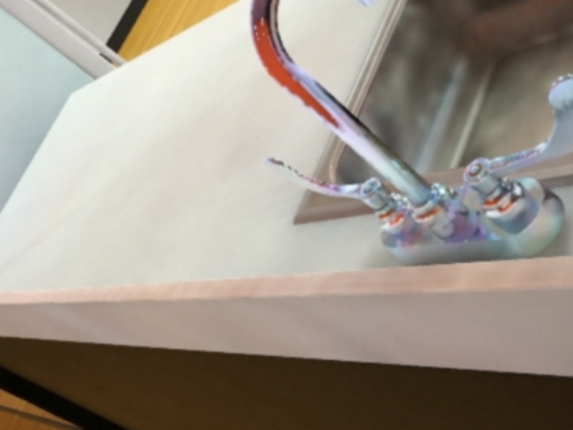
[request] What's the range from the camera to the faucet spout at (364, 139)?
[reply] Approximately 0.54 meters
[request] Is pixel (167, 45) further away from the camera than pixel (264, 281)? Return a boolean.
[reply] True
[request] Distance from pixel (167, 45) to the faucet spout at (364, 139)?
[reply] Approximately 1.05 meters
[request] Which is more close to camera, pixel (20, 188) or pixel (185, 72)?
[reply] Pixel (185, 72)
